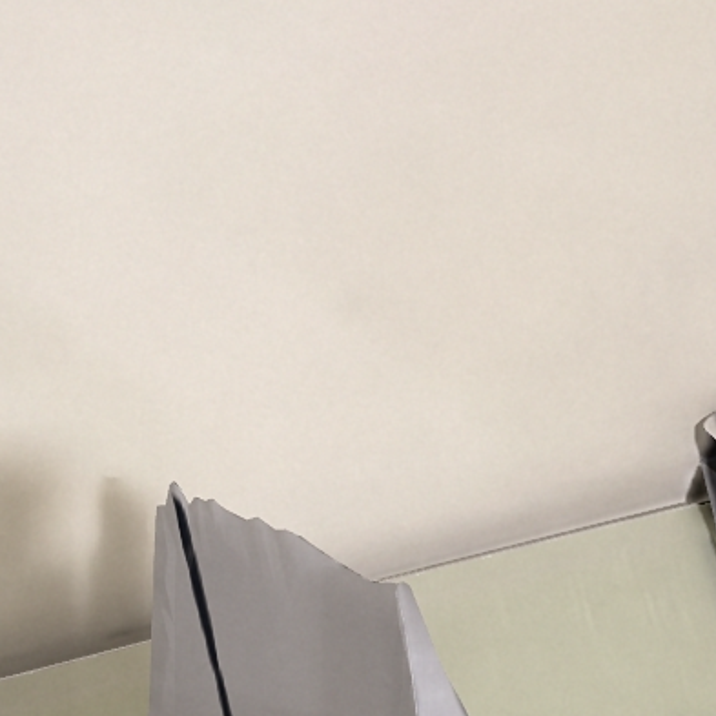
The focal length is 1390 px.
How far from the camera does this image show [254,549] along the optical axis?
0.192 m

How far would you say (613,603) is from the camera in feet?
1.305

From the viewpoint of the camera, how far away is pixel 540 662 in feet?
1.285

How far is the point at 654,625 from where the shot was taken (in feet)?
1.275

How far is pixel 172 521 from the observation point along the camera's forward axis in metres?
0.241

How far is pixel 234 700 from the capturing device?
20.9 centimetres

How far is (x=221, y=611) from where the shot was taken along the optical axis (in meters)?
0.213

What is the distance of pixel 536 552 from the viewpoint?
0.419 meters

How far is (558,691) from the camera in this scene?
1.257ft

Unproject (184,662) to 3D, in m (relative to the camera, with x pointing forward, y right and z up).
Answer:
(0.242, -0.030, -0.053)

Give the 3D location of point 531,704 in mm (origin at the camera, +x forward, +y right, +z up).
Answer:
(383, 48, -97)
